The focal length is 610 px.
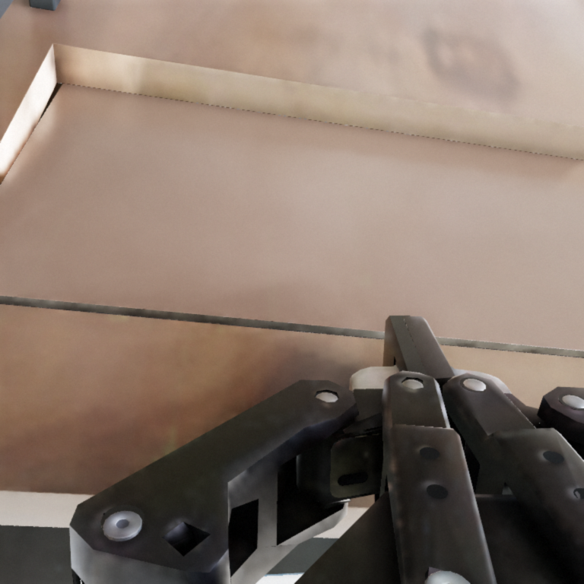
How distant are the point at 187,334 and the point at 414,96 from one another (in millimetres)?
191

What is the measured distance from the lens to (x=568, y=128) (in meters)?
0.31

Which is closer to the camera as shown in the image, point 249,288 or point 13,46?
point 249,288

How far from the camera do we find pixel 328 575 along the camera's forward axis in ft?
0.27

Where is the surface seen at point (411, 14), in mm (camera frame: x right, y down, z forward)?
(74, -172, 377)

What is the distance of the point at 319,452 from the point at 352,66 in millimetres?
246

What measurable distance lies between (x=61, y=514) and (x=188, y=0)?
283mm

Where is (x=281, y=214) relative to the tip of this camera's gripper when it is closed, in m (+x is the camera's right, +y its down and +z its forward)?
(-0.034, -0.045, 0.059)

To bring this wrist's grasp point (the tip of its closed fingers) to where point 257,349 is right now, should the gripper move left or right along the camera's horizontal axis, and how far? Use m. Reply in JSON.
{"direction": "left", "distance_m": 0.040}

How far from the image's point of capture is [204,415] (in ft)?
0.51

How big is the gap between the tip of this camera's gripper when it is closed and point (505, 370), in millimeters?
39

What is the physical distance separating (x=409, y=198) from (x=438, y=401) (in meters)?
0.15

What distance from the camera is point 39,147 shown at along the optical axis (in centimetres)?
23.6

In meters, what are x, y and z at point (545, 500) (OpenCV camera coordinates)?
(0.036, 0.030, 0.087)

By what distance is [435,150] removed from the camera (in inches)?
11.82

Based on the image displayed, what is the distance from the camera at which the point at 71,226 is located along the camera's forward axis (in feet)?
0.66

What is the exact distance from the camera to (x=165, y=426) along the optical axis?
0.15 meters

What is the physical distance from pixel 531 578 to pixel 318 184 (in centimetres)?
19.2

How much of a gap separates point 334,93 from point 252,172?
0.243ft

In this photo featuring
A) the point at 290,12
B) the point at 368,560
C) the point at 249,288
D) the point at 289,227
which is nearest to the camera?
the point at 368,560

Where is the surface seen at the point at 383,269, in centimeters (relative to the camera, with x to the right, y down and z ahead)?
(3.2, -0.8, 21.4)

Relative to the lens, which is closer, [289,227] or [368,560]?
[368,560]

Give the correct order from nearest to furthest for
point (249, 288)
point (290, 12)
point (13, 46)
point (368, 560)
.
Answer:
point (368, 560) → point (249, 288) → point (13, 46) → point (290, 12)

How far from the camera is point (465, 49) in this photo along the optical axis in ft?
1.16

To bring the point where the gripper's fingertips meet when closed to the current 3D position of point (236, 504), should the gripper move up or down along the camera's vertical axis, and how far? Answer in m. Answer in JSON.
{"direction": "down", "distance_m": 0.019}

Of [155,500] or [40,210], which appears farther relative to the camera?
[40,210]

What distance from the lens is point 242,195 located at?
9.29 inches
